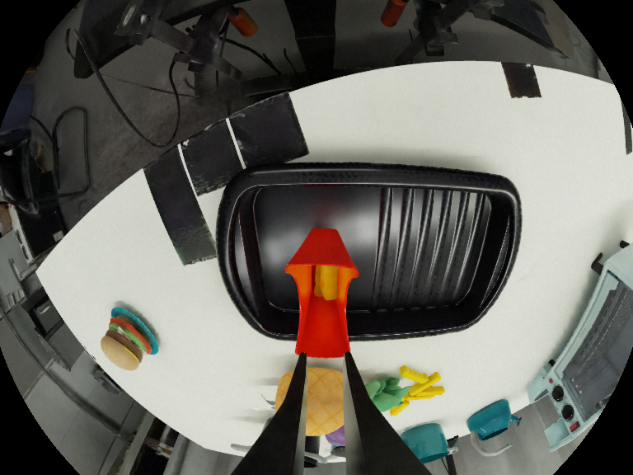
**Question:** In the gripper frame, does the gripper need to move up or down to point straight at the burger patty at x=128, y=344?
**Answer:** down

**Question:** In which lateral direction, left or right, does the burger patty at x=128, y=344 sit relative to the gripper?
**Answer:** left

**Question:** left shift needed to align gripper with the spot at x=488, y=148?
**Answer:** nope

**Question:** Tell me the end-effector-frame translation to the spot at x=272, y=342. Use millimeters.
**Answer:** left by 54 millimeters, down by 103 millimeters, forward by 115 millimeters

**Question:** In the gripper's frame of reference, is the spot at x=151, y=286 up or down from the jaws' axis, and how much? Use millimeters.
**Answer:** down by 40 millimeters

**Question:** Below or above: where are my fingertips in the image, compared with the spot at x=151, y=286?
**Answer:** below

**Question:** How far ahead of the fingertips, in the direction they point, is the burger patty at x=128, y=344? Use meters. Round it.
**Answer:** 0.08 meters

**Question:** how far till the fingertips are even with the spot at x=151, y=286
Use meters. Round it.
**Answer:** 0.12 meters

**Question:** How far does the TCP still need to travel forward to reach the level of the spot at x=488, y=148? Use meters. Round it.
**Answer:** 0.09 meters

